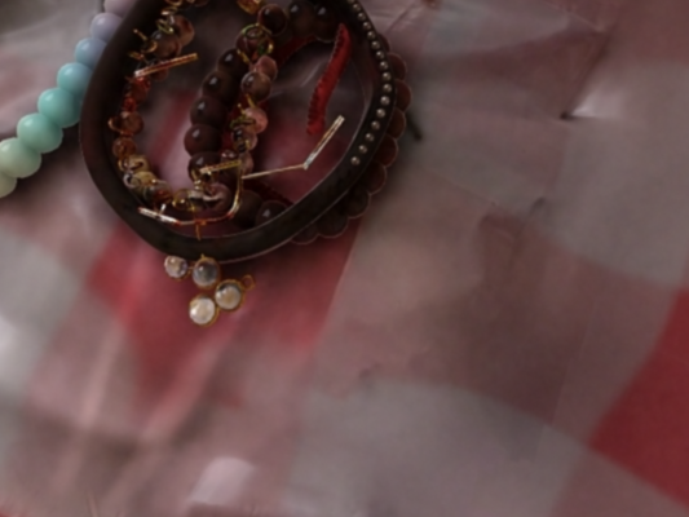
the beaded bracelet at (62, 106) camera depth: 98 mm
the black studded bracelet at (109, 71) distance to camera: 99 mm
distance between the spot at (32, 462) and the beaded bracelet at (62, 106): 82 mm
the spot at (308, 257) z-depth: 109 mm
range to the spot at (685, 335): 112 mm
